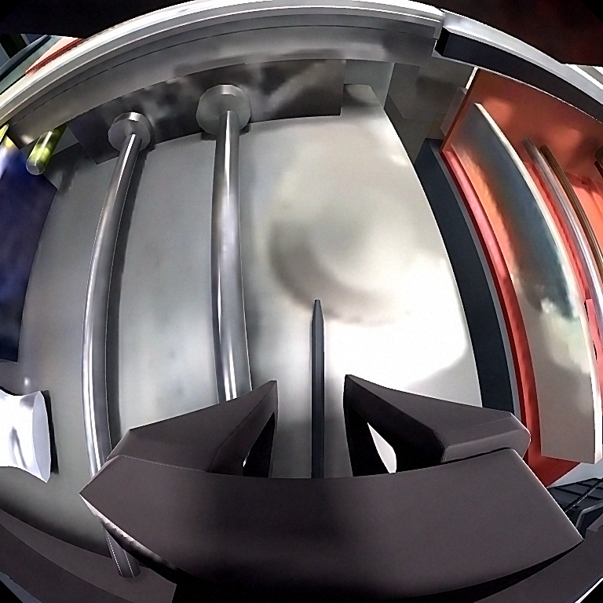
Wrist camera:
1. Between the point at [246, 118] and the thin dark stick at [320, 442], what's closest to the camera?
The thin dark stick at [320, 442]
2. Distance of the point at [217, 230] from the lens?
14.1 centimeters
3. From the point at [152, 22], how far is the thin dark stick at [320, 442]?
27.3 centimeters
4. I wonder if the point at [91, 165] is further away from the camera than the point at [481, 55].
Yes
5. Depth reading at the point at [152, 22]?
9.8 centimeters
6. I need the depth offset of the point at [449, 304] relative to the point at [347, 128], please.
-4.5 centimeters
